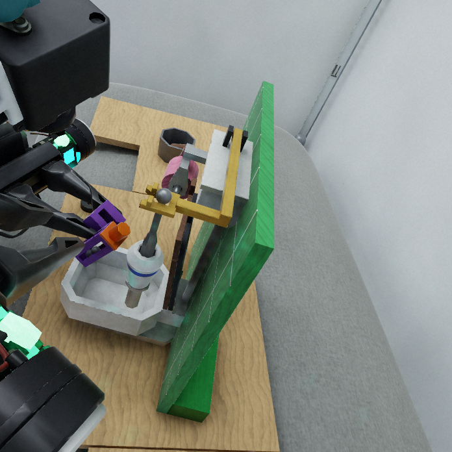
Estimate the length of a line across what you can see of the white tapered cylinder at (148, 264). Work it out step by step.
Actual size ≈ 2.0 cm
Endpoints: (127, 264), (162, 264)
Apparent size = 162 - 127 = 35 px
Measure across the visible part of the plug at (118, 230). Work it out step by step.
Actual size ≈ 1.9 cm
Endpoints: (106, 242), (126, 223)
Apparent size = sqrt((126 - 106)^2 + (242 - 223)^2) = 28 px
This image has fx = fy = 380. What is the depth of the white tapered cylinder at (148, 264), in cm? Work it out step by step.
Distance = focal length * actual size / apparent size = 380 * 2.0 / 35 = 21.7 cm
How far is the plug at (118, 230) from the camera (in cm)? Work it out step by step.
Distance = focal length * actual size / apparent size = 380 * 1.9 / 28 = 25.8 cm
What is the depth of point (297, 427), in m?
0.37
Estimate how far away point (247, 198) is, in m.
0.23
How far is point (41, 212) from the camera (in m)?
0.20
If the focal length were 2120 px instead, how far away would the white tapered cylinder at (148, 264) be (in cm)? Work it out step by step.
Distance = focal length * actual size / apparent size = 2120 * 2.0 / 35 = 121.1 cm
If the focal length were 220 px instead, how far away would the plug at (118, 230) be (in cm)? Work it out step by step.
Distance = focal length * actual size / apparent size = 220 * 1.9 / 28 = 14.9 cm
